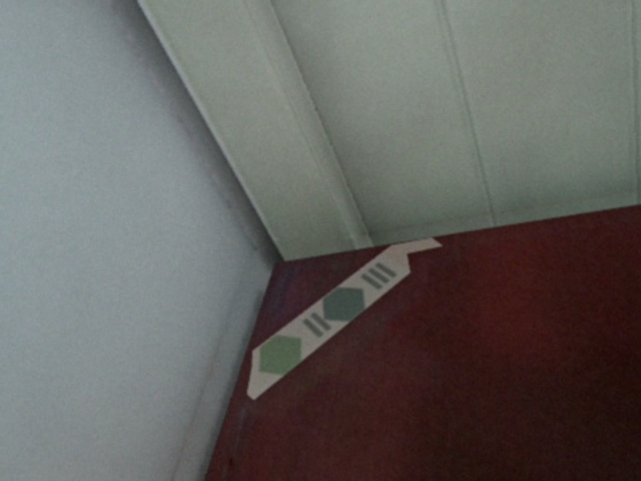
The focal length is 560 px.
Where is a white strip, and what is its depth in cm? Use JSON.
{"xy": [335, 306], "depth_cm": 38.4}
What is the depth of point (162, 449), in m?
0.330
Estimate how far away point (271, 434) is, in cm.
32.4
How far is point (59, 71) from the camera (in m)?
0.308
